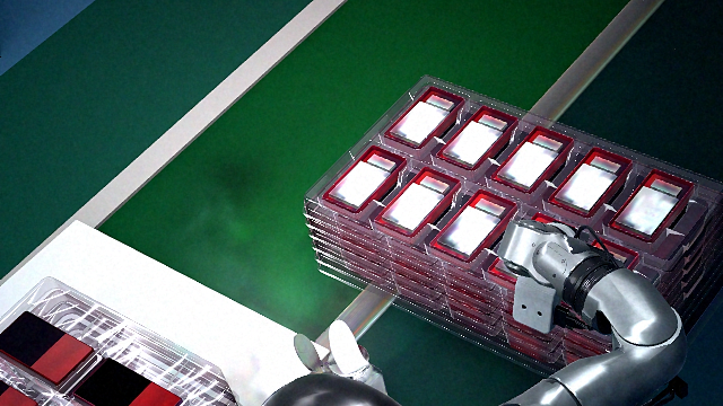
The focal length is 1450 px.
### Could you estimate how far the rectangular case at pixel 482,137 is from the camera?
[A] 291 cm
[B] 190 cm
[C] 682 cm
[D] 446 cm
[B] 190 cm

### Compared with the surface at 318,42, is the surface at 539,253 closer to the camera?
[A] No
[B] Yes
[B] Yes

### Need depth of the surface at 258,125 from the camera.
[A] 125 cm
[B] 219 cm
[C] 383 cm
[B] 219 cm

